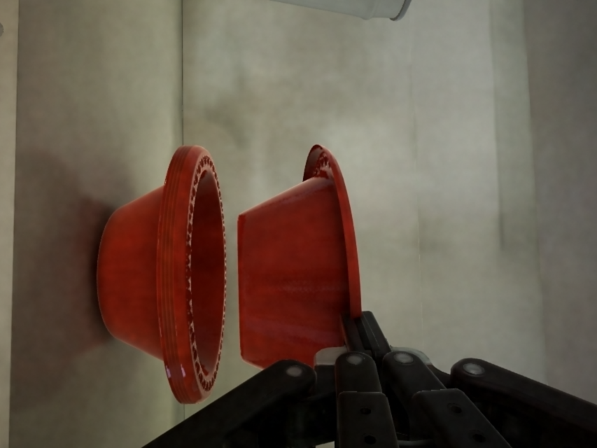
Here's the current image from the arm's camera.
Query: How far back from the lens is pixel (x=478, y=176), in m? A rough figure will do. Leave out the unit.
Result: 0.47
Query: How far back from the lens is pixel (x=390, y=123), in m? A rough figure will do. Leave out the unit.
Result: 0.46
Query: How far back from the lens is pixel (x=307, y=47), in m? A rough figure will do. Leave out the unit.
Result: 0.46
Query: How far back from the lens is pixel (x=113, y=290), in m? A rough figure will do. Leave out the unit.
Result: 0.21
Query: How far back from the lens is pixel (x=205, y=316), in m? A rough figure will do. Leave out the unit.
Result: 0.30
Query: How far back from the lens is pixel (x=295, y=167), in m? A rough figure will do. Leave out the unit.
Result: 0.45
